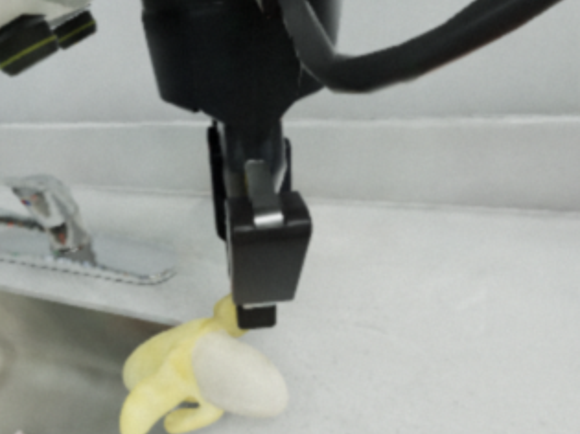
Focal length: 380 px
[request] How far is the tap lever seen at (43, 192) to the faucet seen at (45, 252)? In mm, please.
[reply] 92
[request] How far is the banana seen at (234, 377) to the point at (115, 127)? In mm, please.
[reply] 381
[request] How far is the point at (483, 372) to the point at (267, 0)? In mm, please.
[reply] 292
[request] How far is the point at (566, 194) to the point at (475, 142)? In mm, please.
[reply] 98
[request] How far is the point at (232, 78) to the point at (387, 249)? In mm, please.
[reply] 308
